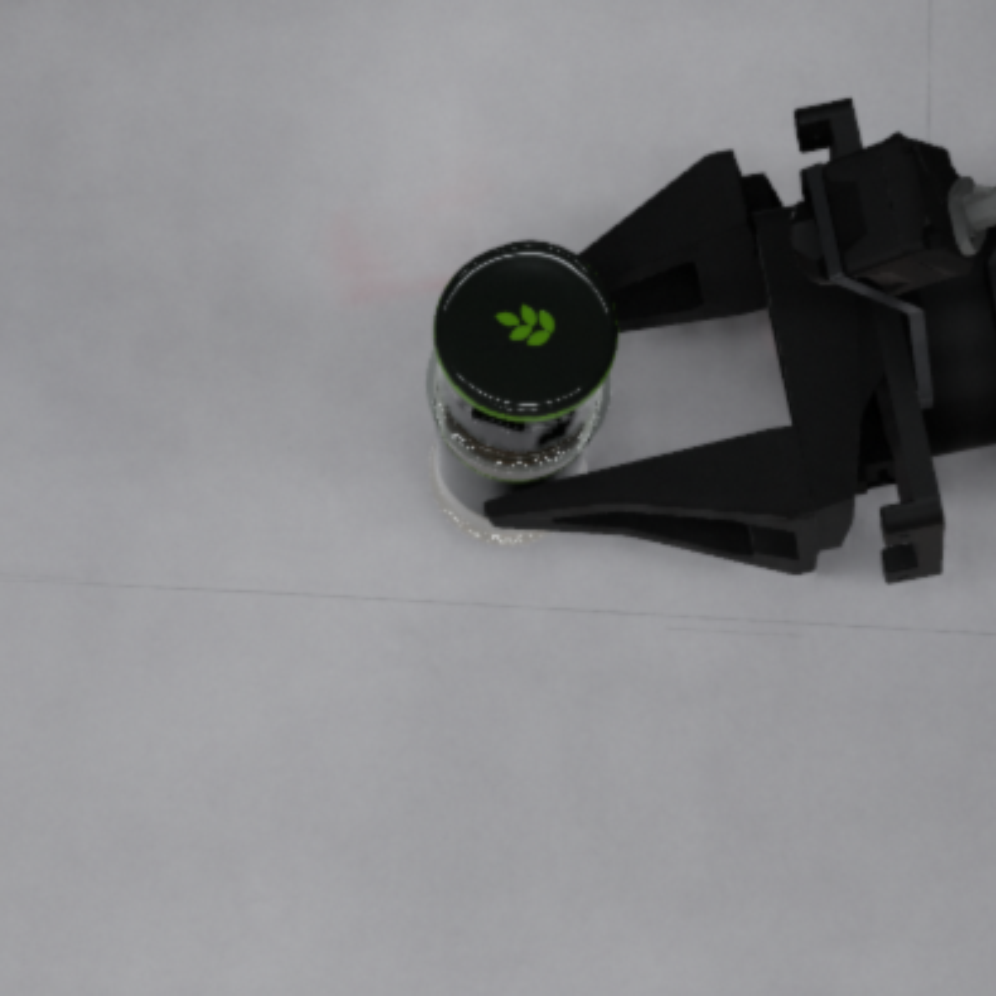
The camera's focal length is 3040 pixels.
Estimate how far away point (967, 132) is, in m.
0.806
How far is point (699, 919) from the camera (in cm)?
74.8
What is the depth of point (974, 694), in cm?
76.2
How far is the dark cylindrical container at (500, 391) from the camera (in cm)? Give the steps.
Real size: about 4.2 cm
Edge pixels: (426, 383), (609, 404)
Size in the image = sqrt((609 - 426)^2 + (404 - 383)^2) = 184 px
Depth = focal length * real size / size in the image = 3040 * 4.2 / 184 = 69.4 cm
